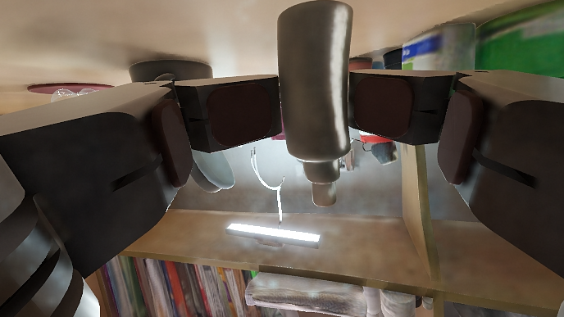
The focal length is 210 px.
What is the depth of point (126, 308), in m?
0.748
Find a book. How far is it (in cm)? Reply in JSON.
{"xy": [239, 297], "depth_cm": 59.9}
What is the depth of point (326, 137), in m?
0.112
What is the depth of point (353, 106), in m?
0.121
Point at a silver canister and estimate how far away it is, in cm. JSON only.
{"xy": [319, 37], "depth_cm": 10.2}
